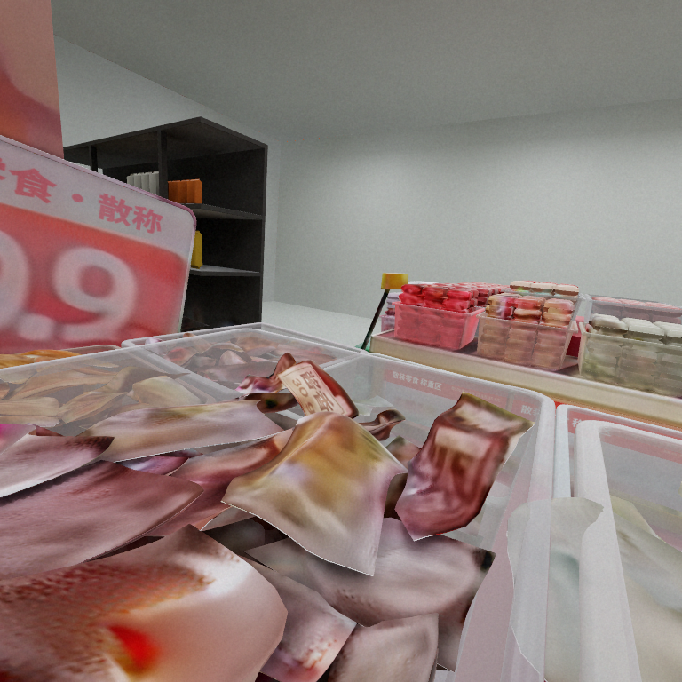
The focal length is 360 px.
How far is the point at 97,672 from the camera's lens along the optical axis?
0.321ft

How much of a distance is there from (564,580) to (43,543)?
0.596 ft

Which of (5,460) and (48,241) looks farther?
(48,241)

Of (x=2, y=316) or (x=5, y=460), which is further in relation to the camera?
(x=2, y=316)

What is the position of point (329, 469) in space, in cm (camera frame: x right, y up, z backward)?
(-0.6, -6.0, -16.7)

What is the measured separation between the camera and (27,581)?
110mm

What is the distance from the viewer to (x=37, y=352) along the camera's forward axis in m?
0.44

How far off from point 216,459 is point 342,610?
0.396ft

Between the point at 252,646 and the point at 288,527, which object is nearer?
the point at 252,646

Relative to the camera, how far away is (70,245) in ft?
1.71

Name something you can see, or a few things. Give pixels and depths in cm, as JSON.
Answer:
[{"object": "snack packet", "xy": [454, 487], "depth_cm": 20.9}, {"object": "wrapped snack", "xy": [310, 487], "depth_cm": 15.0}]

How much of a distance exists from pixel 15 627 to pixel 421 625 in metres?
0.12

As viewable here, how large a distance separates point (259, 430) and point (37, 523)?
0.392 ft

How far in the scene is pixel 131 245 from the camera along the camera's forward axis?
1.942 feet

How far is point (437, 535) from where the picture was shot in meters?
0.18

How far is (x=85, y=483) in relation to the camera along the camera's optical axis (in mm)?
173

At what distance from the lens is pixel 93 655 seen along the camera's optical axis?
10.0 centimetres

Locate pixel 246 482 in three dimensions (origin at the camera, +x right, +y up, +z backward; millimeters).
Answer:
(-42, -64, -160)
